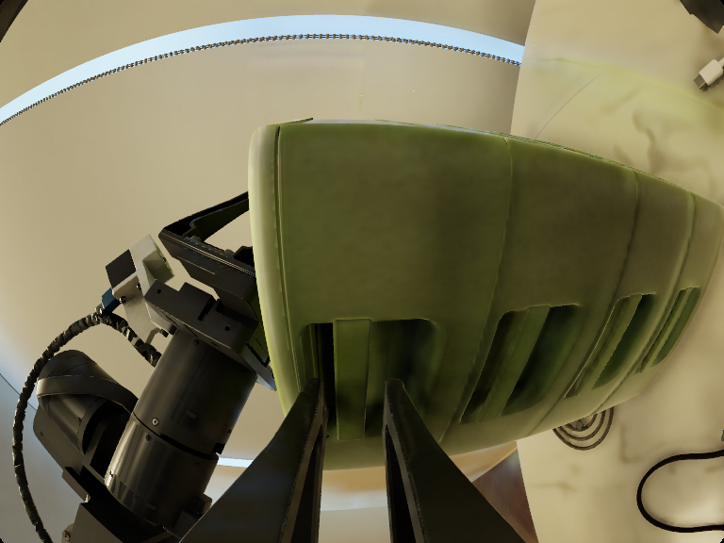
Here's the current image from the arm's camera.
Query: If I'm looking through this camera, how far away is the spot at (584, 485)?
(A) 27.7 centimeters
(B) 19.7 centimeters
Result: (B) 19.7 centimeters
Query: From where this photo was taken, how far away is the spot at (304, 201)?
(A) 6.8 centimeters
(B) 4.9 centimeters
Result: (A) 6.8 centimeters
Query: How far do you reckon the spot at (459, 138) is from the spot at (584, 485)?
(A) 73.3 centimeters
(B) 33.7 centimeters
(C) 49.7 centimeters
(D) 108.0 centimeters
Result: (B) 33.7 centimeters
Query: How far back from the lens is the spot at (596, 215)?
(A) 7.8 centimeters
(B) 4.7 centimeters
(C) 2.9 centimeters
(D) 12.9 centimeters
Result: (A) 7.8 centimeters
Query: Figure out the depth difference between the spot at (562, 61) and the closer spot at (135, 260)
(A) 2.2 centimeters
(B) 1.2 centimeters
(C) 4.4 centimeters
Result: (C) 4.4 centimeters
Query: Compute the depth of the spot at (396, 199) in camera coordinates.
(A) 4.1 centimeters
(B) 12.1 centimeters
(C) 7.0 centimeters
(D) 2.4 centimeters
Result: (C) 7.0 centimeters
